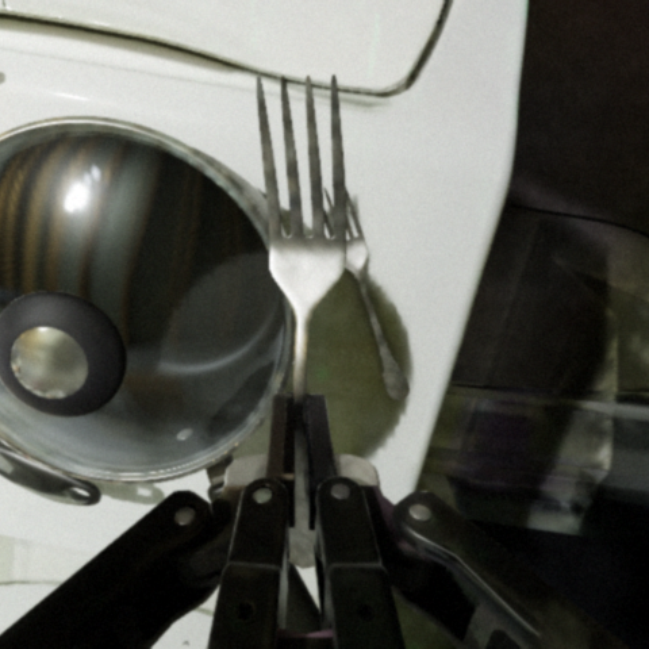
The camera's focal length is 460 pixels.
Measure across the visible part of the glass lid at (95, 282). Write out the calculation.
True size ≈ 18.8 cm
Edges: (49, 119), (153, 483)
Apparent size = √((153 − 49)² + (483 − 119)²) = 379 px
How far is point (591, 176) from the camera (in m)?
1.15
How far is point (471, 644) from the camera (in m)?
0.10
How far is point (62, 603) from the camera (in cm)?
8.8
